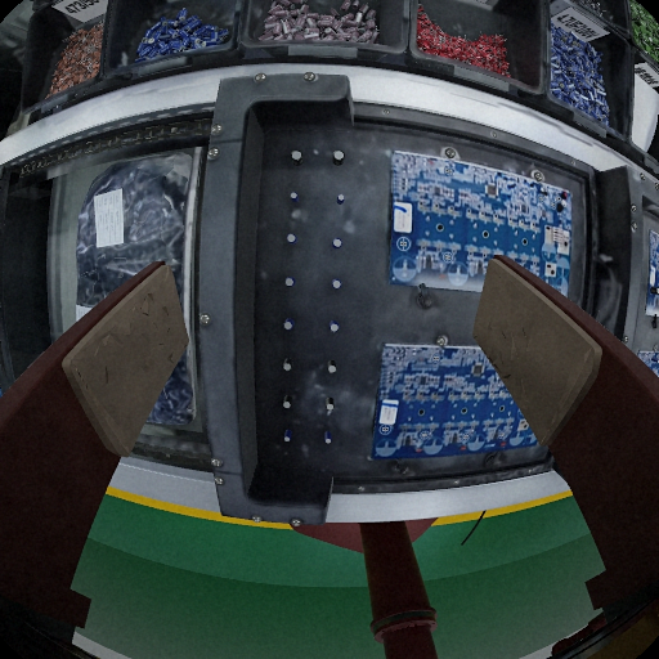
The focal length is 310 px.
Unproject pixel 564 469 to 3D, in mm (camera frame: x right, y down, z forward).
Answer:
(41, 25, 40)

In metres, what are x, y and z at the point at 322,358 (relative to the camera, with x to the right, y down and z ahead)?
(-0.005, 0.020, 0.215)

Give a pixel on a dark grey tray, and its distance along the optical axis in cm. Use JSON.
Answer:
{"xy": [301, 480], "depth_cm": 21.7}

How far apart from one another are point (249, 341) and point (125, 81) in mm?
296

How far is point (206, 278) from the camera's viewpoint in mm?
157

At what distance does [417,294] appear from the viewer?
208mm

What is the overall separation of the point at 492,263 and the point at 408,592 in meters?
0.71

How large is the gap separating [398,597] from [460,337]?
602 mm

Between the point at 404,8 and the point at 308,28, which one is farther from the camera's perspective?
the point at 308,28

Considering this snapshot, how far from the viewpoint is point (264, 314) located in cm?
20.8

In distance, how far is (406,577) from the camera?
1.684 feet

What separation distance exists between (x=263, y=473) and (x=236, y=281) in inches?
6.01

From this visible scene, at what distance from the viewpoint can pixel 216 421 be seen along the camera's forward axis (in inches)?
6.80

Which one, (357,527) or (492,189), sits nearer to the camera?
(492,189)

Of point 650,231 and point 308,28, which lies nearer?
point 308,28

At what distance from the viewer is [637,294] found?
0.535 ft

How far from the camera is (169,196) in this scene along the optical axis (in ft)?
0.88

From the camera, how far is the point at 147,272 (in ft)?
0.20
